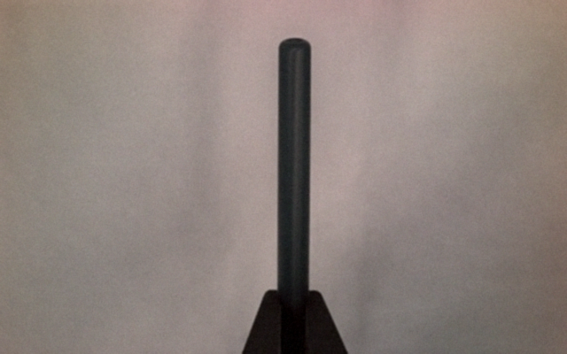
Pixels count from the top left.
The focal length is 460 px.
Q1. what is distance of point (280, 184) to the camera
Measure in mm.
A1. 84 mm

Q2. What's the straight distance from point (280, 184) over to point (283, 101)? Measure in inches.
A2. 0.6 in

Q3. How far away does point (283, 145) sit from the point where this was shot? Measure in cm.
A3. 7.9 cm

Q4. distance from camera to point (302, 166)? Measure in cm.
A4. 8.1 cm

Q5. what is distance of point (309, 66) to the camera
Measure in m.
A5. 0.072 m

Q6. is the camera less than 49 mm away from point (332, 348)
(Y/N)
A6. N

